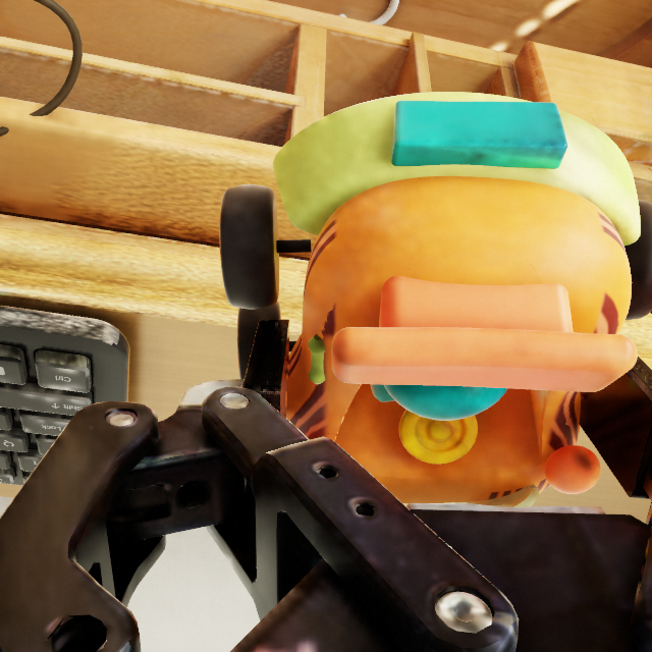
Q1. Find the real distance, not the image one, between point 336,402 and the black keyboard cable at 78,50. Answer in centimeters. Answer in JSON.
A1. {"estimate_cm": 18.2}

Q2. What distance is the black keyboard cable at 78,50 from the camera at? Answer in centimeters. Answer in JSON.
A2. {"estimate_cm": 24.9}

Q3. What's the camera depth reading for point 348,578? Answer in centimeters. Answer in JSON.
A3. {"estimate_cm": 8.0}

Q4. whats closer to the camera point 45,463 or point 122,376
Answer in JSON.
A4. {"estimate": "point 45,463"}

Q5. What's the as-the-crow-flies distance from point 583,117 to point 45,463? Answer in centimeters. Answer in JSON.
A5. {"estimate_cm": 39.7}

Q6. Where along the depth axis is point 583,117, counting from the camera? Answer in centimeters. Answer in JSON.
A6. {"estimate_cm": 41.2}

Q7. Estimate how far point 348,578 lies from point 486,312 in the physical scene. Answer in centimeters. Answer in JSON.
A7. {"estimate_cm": 5.0}

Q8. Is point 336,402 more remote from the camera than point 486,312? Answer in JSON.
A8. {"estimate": true}

